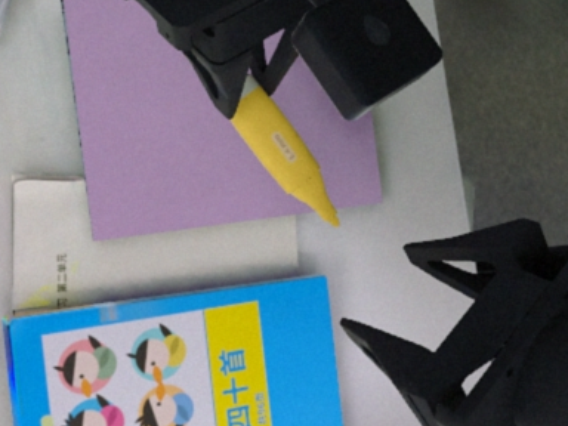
Input: So how far is the blue picture cover book @ (132, 382) from the yellow highlighter @ (284, 159)? No need to be exact. Tell me briefly.
Output: Somewhere around 17 centimeters.
Input: So how far is the spot at (127, 406) from the spot at (519, 141)? No need to be exact. Tell me briefly.
Output: Somewhere around 120 centimeters.
Input: So how far is the spot at (448, 382) from the spot at (145, 67)? No need to be exact. Tell me briefly.
Output: Somewhere around 28 centimeters.
Input: So how far is the spot at (320, 422) from the spot at (272, 363)? No need to be exact. Tell me briefly.
Output: Somewhere around 5 centimeters.
Input: distance camera the yellow highlighter @ (284, 159)
No need to be exact. Answer in a sentence.
Output: Its depth is about 38 centimeters.
Input: Given 24 centimeters, is the blue picture cover book @ (132, 382) nearer the camera than that? Answer yes or no.
Output: No.
